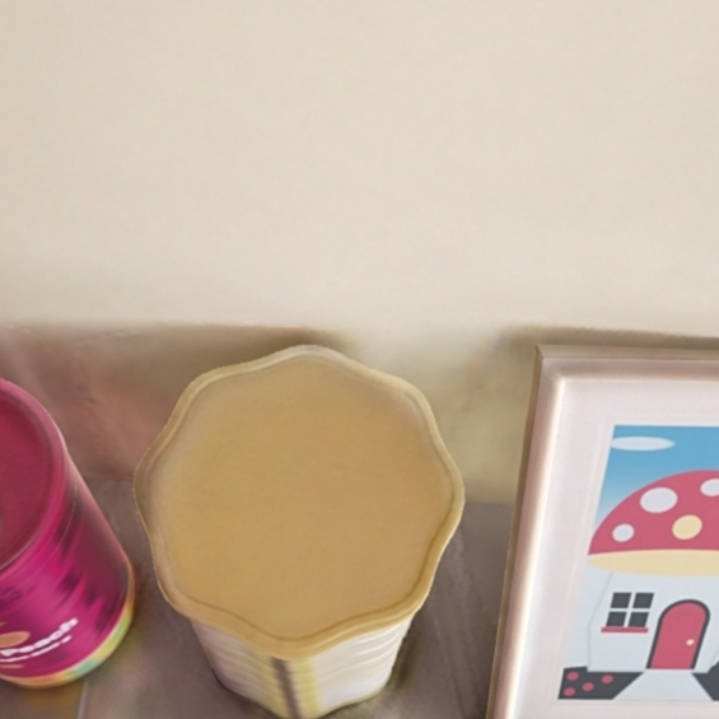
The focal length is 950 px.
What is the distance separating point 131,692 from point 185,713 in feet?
0.088

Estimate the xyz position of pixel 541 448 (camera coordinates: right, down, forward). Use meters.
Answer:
(0.068, 0.034, 0.352)

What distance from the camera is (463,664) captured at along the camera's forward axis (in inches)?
17.76

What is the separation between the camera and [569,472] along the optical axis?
362 millimetres

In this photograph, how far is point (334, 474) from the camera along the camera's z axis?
326 mm

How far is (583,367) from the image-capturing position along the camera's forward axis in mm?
336

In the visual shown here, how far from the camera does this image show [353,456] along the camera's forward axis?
33.0 centimetres

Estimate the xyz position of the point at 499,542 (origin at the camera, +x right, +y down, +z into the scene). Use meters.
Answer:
(0.072, 0.095, 0.482)

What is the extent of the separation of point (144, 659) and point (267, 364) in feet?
0.610

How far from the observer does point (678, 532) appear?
0.378 metres

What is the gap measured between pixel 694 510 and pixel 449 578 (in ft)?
0.466

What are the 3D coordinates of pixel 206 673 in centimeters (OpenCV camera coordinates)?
(-7.2, 14.8, 44.5)

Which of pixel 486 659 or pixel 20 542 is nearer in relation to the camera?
pixel 20 542

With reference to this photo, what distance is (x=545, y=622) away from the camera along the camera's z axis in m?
0.398

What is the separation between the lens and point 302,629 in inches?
11.79

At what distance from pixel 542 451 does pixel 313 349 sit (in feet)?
0.307

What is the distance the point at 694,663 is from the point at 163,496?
25.0 centimetres

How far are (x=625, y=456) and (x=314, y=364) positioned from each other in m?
0.124

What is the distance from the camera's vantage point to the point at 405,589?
307 mm
